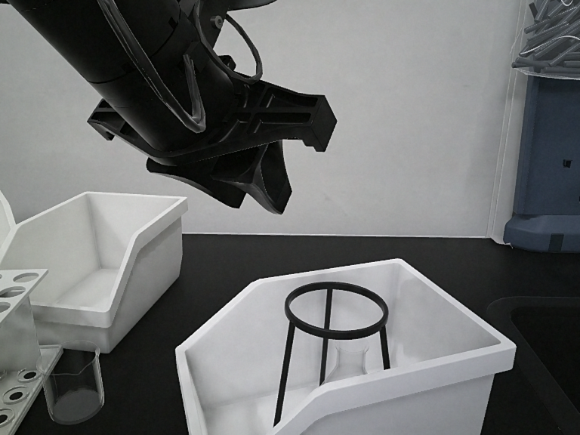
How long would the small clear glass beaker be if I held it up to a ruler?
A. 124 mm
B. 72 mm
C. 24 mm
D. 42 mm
B. 72 mm
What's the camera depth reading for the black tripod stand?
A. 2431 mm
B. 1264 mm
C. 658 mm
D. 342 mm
D. 342 mm
